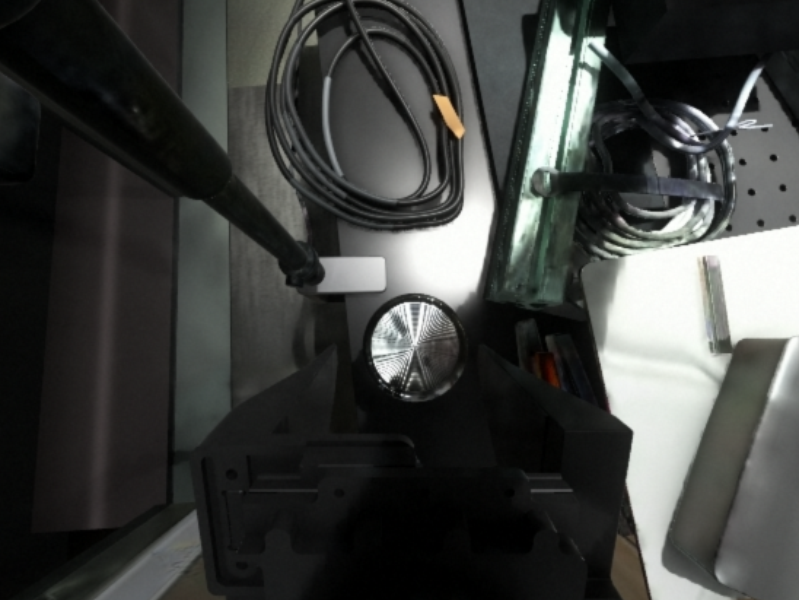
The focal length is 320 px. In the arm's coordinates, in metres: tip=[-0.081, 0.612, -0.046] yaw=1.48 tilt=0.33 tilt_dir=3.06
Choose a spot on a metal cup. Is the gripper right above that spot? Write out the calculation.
Metal cup: at (411, 345)
Going straight down, the gripper lands at: (406, 354)
Offset right in the image ≈ 0.003 m
Offset up in the image ≈ 0.005 m
Image right, in the arm's axes = (cos(yaw), sin(yaw)) = (cos(1.48), sin(1.48)) = (0.091, 0.996)
Image up, in the arm's axes = (-sin(yaw), cos(yaw)) = (-0.996, 0.091)
Move = offset right × image right + offset up × image up = 0.003 × (0.091, 0.996) + 0.005 × (-0.996, 0.091) = (-0.005, 0.003) m
Goal = tip + move = (-0.081, 0.612) + (-0.005, 0.003) = (-0.086, 0.615) m
Length of the move = √((-0.005)² + 0.003²) = 0.006 m
Lined up (within 0.02 m)? 0.006 < 0.02, so yes
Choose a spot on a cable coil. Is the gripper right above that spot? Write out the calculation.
Cable coil: at (416, 19)
Going straight down, the gripper lands at: (406, 354)
Offset right in the image ≈ 0.012 m
Offset up in the image ≈ 0.280 m
Image right, in the arm's axes = (cos(yaw), sin(yaw)) = (cos(1.48), sin(1.48)) = (0.091, 0.996)
Image up, in the arm's axes = (-sin(yaw), cos(yaw)) = (-0.996, 0.091)
Move = offset right × image right + offset up × image up = 0.012 × (0.091, 0.996) + 0.280 × (-0.996, 0.091) = (-0.278, 0.037) m
Goal = tip + move = (-0.081, 0.612) + (-0.278, 0.037) = (-0.359, 0.649) m
Length of the move = √((-0.278)² + 0.037²) = 0.280 m
Lined up (within 0.02 m)? 0.280 ≥ 0.02, so no
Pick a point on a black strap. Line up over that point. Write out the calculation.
Black strap: at (669, 186)
Going straight down, the gripper lands at: (406, 354)
Offset right in the image ≈ 0.180 m
Offset up in the image ≈ 0.113 m
Image right, in the arm's axes = (cos(yaw), sin(yaw)) = (cos(1.48), sin(1.48)) = (0.091, 0.996)
Image up, in the arm's axes = (-sin(yaw), cos(yaw)) = (-0.996, 0.091)
Move = offset right × image right + offset up × image up = 0.180 × (0.091, 0.996) + 0.113 × (-0.996, 0.091) = (-0.096, 0.190) m
Goal = tip + move = (-0.081, 0.612) + (-0.096, 0.190) = (-0.177, 0.802) m
Length of the move = √((-0.096)² + 0.190²) = 0.213 m
Lined up to begin with (within 0.02 m)? 0.213 ≥ 0.02, so no
